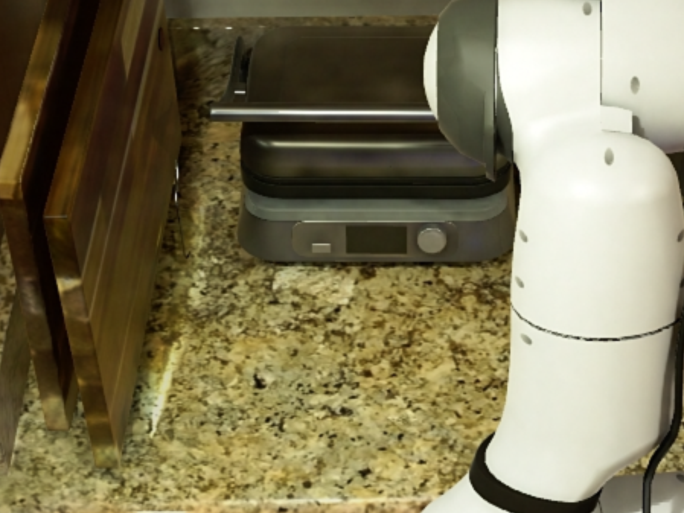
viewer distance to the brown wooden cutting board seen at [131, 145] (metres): 1.78
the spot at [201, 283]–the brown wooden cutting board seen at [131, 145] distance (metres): 0.20
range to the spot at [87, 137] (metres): 1.58
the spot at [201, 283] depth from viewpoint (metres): 1.91
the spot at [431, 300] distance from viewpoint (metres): 1.88
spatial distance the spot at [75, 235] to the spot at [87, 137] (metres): 0.10
